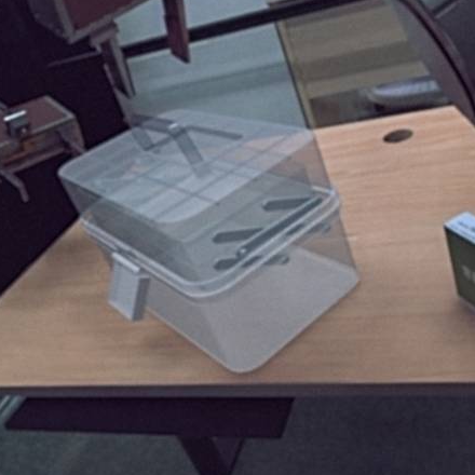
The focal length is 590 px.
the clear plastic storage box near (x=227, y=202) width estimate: 0.261 m
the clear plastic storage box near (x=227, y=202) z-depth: 0.505 m
